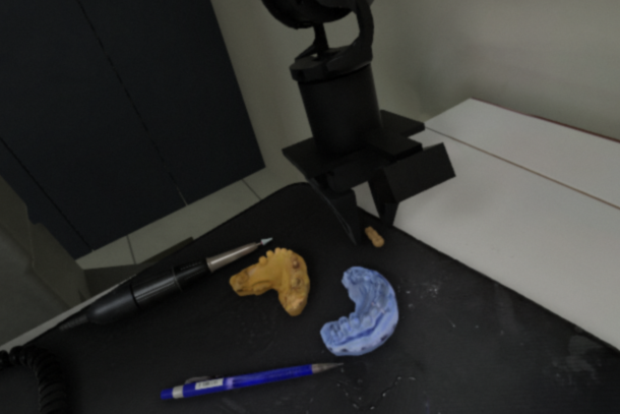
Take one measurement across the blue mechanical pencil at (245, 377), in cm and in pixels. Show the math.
True span ~ 12.2 cm
Opposite edges: (160, 392), (327, 363)
Span in pixels = sqrt((327 - 160)**2 + (392 - 363)**2) = 169 px
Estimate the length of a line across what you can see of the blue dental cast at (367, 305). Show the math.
True span ~ 6.3 cm
Opposite edges: (347, 354), (380, 274)
Span in pixels = sqrt((380 - 347)**2 + (354 - 274)**2) = 87 px
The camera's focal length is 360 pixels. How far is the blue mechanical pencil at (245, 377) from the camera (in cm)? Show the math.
Depth = focal length * true span / span in pixels = 360 * 12.2 / 169 = 26.0 cm
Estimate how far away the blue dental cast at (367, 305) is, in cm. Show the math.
Depth = focal length * true span / span in pixels = 360 * 6.3 / 87 = 26.1 cm
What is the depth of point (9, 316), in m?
0.419
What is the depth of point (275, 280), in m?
0.327
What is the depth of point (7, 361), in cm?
30.5
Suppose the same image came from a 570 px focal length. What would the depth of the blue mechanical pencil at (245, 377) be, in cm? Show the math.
Depth = focal length * true span / span in pixels = 570 * 12.2 / 169 = 41.1 cm
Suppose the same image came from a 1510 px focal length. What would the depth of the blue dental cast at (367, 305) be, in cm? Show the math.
Depth = focal length * true span / span in pixels = 1510 * 6.3 / 87 = 109.3 cm
